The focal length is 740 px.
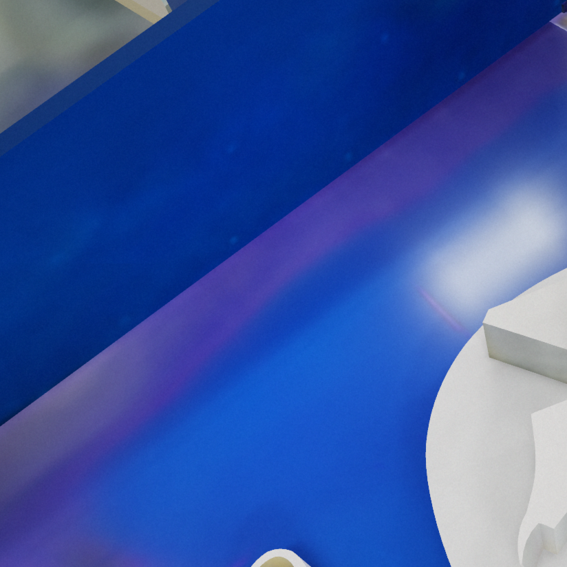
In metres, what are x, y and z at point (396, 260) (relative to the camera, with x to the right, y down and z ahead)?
(0.209, -0.043, 1.387)

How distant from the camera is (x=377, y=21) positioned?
1325 mm

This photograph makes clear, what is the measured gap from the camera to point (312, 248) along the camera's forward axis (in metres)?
1.463

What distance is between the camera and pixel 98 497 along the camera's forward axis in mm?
1326

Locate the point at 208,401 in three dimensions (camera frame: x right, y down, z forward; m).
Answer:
(-0.138, 0.216, 1.357)

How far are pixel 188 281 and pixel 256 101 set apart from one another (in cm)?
40.2

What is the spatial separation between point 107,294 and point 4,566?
0.516 m

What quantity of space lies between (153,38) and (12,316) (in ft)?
1.802

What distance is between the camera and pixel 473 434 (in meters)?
1.060

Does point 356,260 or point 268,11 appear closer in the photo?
point 268,11

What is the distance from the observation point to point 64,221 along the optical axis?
124.0 cm

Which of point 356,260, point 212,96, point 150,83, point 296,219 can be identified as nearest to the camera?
point 150,83

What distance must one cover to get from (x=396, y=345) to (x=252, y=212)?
0.397 metres

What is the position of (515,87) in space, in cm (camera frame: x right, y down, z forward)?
(46.8, -39.6, 151.2)

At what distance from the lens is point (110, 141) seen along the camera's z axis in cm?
118.8

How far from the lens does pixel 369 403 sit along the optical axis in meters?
1.256

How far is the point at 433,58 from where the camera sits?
4.792 feet

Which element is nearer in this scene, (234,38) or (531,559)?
(531,559)

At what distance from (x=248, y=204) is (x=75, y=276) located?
35.7 centimetres

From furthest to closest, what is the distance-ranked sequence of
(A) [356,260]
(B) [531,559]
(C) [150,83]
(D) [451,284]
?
(A) [356,260] → (D) [451,284] → (C) [150,83] → (B) [531,559]

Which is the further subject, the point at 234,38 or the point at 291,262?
the point at 291,262

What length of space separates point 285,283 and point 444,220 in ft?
1.059

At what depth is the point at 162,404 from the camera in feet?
4.542
